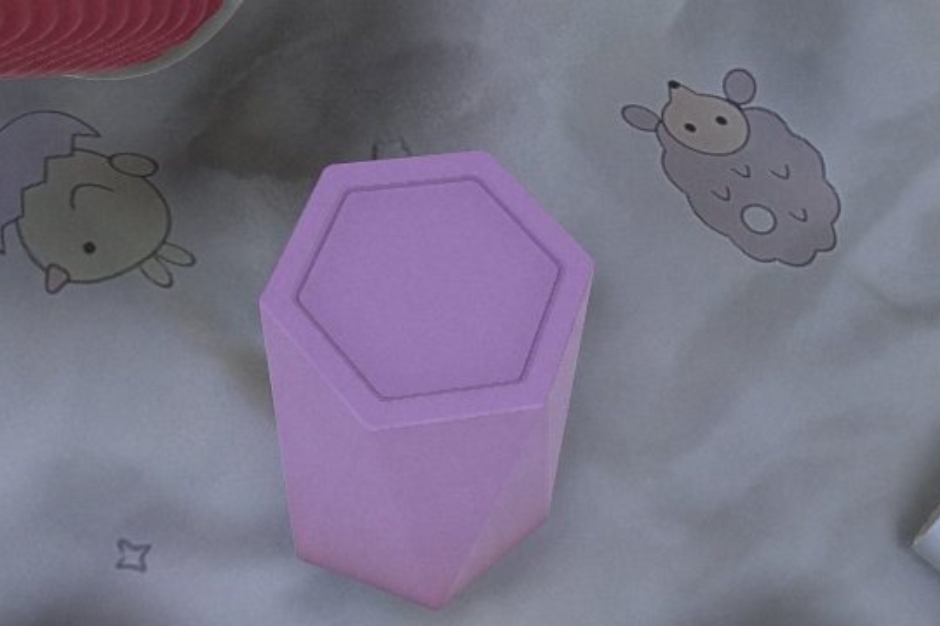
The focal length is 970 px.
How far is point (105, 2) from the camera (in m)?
0.135
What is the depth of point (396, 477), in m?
0.160
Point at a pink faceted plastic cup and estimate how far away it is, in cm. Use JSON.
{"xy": [380, 412], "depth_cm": 14.5}
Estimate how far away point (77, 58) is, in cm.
14.7
